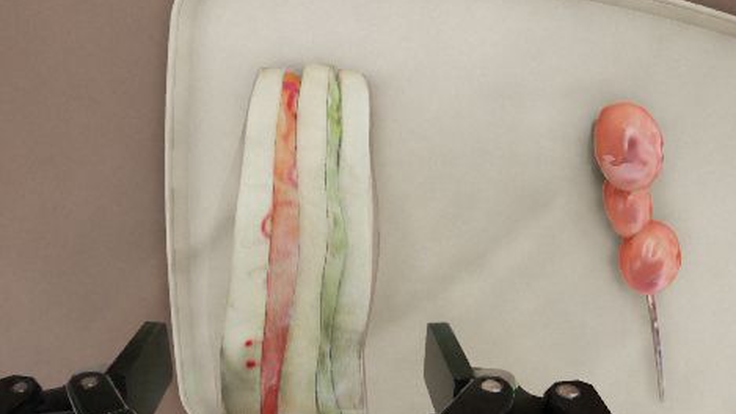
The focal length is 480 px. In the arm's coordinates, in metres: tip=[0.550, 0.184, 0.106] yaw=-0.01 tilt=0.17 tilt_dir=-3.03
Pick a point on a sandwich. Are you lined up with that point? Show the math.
Sandwich: at (303, 218)
Spot straight below the gripper: (316, 297)
Gap right in the picture ≈ 0.000 m
Gap up in the picture ≈ 0.040 m
Picture right, in the arm's axes = (cos(yaw), sin(yaw)) = (cos(-0.01), sin(-0.01)) = (1.000, -0.010)
Picture up, in the arm's axes = (-sin(yaw), cos(yaw)) = (0.010, 1.000)
Move = gap right × picture right + gap up × picture up = 0.000 × (1.000, -0.010) + 0.040 × (0.010, 1.000) = (0.000, 0.040) m
Goal = tip + move = (0.550, 0.184) + (0.000, 0.040) = (0.550, 0.224) m
Length of the move = √(0.000² + 0.040²) = 0.040 m
Lined up (within 0.02 m)? 0.040 ≥ 0.02, so no
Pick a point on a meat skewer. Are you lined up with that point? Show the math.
Meat skewer: at (655, 250)
Spot straight below the gripper: (316, 297)
Gap right in the picture ≈ 0.152 m
Gap up in the picture ≈ 0.021 m
Picture right, in the arm's axes = (cos(yaw), sin(yaw)) = (cos(-0.01), sin(-0.01)) = (1.000, -0.010)
Picture up, in the arm's axes = (-sin(yaw), cos(yaw)) = (0.010, 1.000)
Move = gap right × picture right + gap up × picture up = 0.152 × (1.000, -0.010) + 0.021 × (0.010, 1.000) = (0.152, 0.019) m
Goal = tip + move = (0.550, 0.184) + (0.152, 0.019) = (0.702, 0.203) m
Length of the move = √(0.152² + 0.019²) = 0.153 m
Lined up (within 0.02 m)? 0.153 ≥ 0.02, so no
